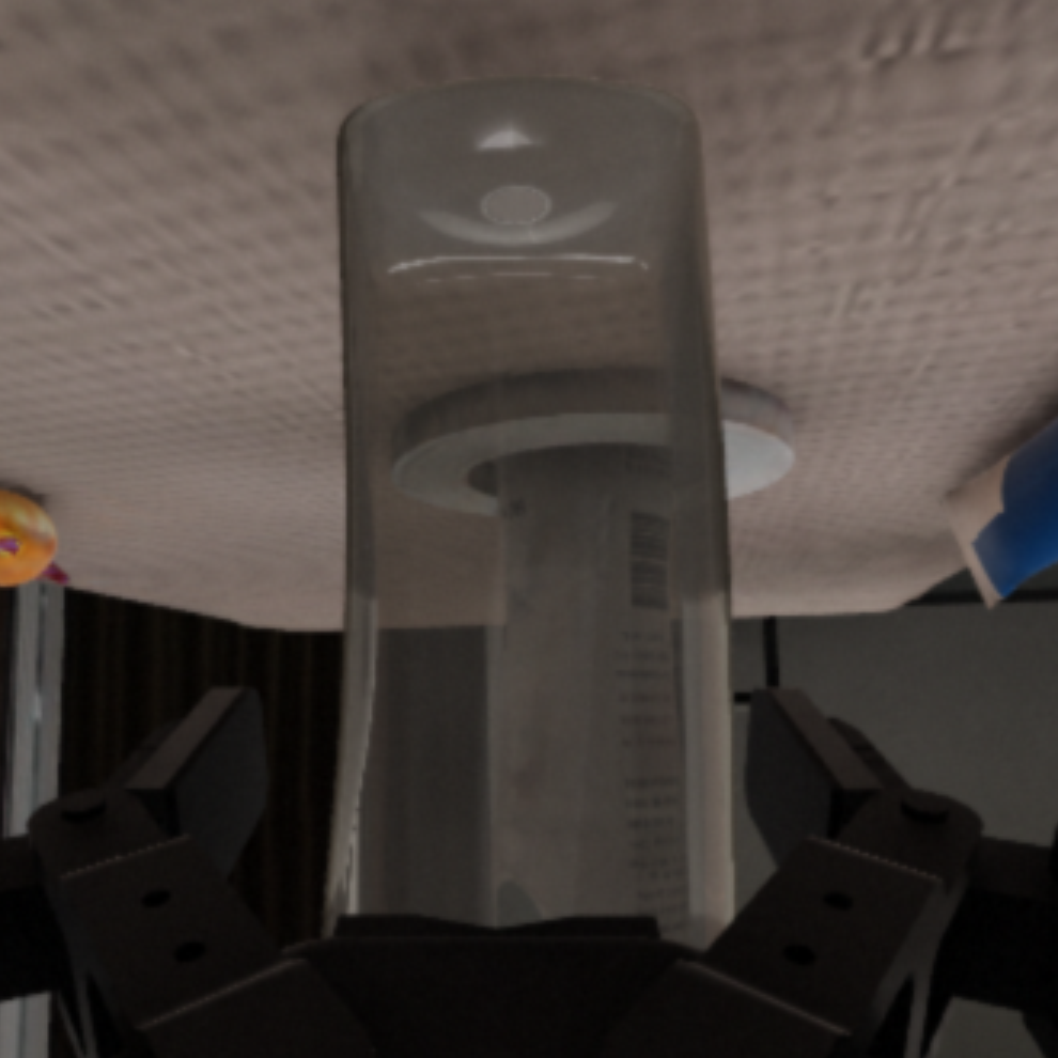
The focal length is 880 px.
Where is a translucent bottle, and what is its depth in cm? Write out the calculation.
Pixel: (537, 626)
Opposite edges: (346, 505), (727, 513)
Size in the image = √((727 - 346)² + (513 - 505)²) = 381 px
Actual size ≈ 5.1 cm
Distance from the camera = focal length · actual size / size in the image = 880 · 5.1 / 381 = 11.8 cm
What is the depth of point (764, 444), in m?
0.263
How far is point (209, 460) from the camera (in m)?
0.319
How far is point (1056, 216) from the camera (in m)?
0.167
